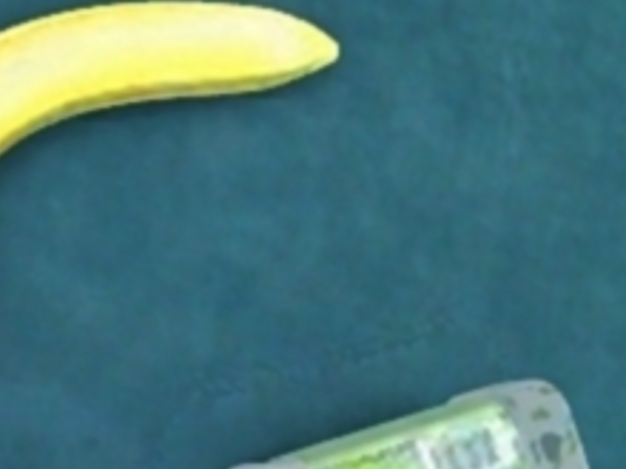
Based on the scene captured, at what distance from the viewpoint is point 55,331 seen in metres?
0.35

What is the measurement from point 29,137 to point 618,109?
0.876ft

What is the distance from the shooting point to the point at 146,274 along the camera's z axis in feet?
1.21

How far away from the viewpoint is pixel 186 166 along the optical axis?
385 mm

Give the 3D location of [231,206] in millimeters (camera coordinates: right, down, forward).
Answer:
(-32, -11, 389)

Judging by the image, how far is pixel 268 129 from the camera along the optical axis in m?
0.40

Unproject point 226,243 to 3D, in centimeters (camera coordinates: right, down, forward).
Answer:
(-3.4, 0.3, 38.4)

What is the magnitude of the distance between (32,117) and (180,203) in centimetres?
6.7

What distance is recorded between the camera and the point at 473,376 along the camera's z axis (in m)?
0.41

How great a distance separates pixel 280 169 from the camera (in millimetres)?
400

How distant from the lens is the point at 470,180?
1.420 ft

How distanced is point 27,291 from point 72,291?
0.64 inches

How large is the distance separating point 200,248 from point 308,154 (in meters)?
0.06

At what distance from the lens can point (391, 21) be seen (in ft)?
1.43

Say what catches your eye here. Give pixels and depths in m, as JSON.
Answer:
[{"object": "yellow banana", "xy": [132, 58], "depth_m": 0.351}]
